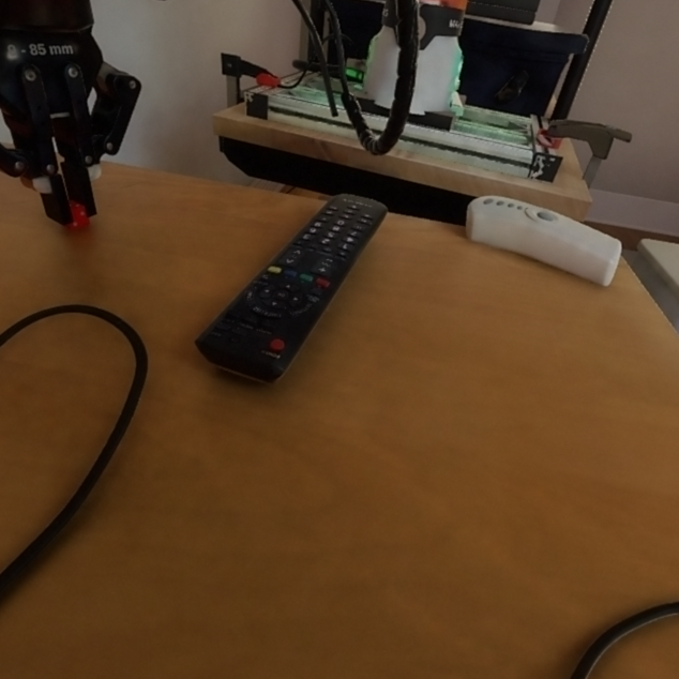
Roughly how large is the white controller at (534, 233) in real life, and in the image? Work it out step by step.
True span: about 12.8 cm
Edges: (468, 210), (617, 262)
Span in pixels = sqrt((617 - 468)^2 + (262 - 210)^2) = 158 px
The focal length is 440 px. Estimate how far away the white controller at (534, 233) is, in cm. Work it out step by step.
Depth = focal length * true span / span in pixels = 440 * 12.8 / 158 = 35.6 cm
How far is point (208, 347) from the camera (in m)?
0.222
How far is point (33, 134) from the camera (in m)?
0.277
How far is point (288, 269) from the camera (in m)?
0.282
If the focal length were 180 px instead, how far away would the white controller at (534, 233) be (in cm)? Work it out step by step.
Depth = focal length * true span / span in pixels = 180 * 12.8 / 158 = 14.6 cm
